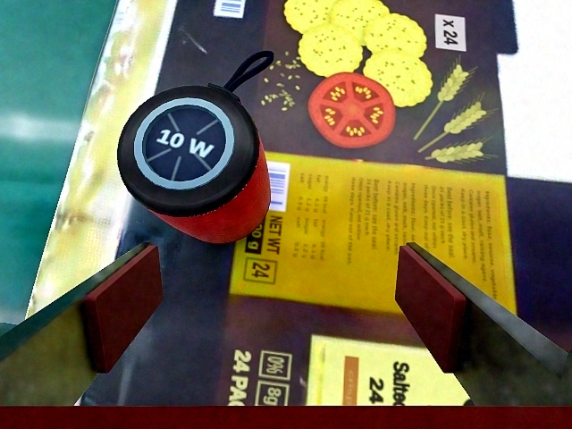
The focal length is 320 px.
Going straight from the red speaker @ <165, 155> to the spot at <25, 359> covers 113 millimetres.
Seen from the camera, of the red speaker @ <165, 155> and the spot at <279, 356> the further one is the spot at <279, 356>.
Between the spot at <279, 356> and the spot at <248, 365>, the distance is 21 millimetres.
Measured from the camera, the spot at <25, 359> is 64 millimetres away.
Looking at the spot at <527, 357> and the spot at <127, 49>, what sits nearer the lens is the spot at <527, 357>.
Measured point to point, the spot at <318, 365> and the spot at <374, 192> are 130 millimetres apart.
